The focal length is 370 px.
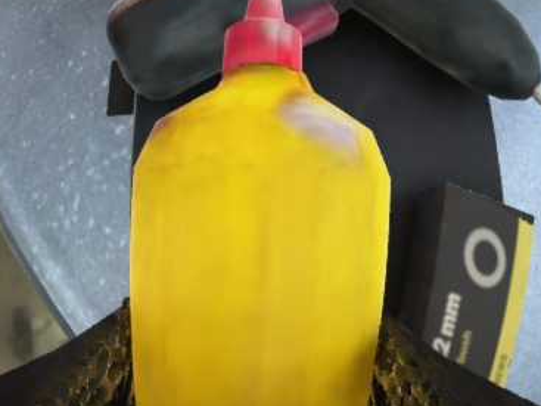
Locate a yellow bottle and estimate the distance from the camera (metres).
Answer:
(279, 287), 0.069 metres

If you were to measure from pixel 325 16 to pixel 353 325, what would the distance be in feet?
0.37

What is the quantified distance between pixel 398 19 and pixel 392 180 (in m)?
0.07

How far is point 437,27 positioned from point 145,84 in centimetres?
11.5

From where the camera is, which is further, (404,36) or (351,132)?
(404,36)

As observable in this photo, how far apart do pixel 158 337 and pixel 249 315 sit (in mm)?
21

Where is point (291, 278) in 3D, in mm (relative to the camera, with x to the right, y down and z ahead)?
(4, 14, 69)

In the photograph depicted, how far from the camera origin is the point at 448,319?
12.0 cm

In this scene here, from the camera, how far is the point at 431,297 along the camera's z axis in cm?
12.1

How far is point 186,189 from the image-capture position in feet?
0.23

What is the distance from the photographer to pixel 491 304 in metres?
0.12

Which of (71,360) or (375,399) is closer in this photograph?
(71,360)

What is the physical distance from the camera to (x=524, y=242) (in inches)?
4.84

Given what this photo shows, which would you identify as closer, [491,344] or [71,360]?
[71,360]

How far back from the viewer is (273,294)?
6.9 cm

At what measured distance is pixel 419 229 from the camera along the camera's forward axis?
0.14 m

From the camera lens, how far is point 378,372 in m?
0.08

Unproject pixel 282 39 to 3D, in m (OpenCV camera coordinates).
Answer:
(0.003, -0.038, 0.080)
